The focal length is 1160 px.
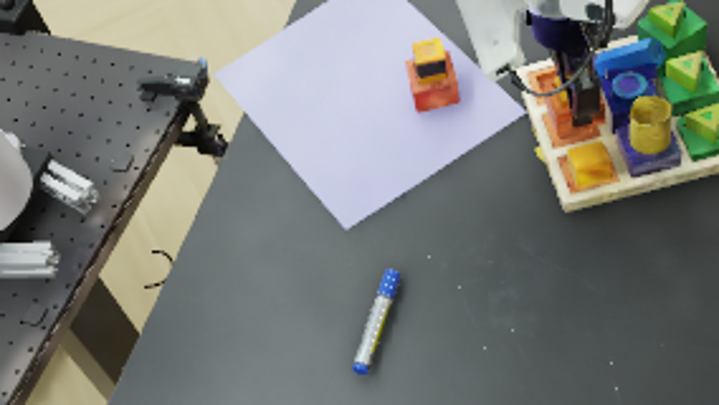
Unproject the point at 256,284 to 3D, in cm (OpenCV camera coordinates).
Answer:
(-11.8, 9.5, 132.7)

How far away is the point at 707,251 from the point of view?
124.3 cm

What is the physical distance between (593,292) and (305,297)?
0.317 meters

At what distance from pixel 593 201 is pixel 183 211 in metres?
1.221

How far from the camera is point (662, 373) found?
46.08 inches

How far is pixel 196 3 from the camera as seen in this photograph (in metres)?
2.703

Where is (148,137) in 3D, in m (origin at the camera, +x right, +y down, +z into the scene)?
(-0.270, -0.082, 1.477)

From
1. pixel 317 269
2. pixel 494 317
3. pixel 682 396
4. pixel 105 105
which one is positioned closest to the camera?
pixel 682 396

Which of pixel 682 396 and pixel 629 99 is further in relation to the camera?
pixel 629 99

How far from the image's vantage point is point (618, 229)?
1.280 meters

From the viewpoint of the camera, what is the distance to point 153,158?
1467 mm

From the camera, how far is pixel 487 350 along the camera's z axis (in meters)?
1.222

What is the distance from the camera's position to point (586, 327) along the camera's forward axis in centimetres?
121.6

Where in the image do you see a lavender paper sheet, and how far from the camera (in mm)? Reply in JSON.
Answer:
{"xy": [345, 77], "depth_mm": 1485}

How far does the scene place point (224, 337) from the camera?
4.241ft

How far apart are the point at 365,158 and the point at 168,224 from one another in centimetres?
102.1

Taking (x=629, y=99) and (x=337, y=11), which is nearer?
(x=629, y=99)

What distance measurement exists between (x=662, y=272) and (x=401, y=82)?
1.360 feet

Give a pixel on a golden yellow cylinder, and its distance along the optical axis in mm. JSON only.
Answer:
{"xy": [644, 132], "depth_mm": 1252}
